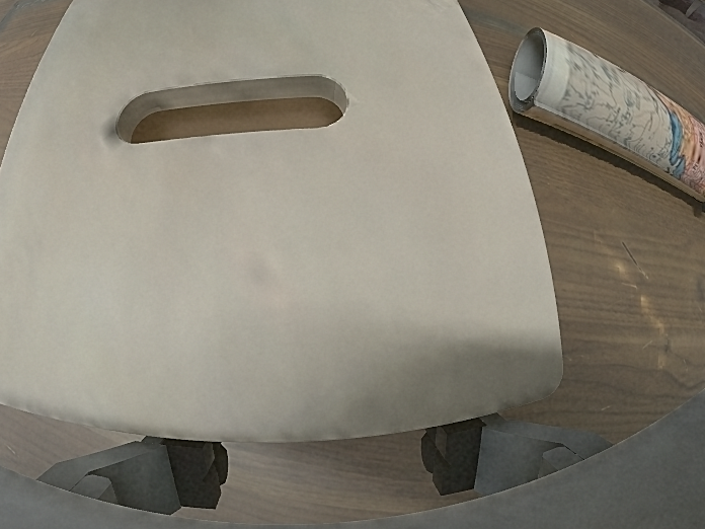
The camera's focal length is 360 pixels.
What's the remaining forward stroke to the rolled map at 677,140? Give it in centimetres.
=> Still 6.6 centimetres.
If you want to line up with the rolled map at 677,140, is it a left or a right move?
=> Going by the photo, right.
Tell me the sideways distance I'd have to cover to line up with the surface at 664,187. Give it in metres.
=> Estimate: 0.304 metres to the right.
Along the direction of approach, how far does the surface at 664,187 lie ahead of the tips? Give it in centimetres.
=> Approx. 11.3 centimetres.
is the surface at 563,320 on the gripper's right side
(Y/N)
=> Y
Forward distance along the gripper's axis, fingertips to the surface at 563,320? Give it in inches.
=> 3.6 inches more.
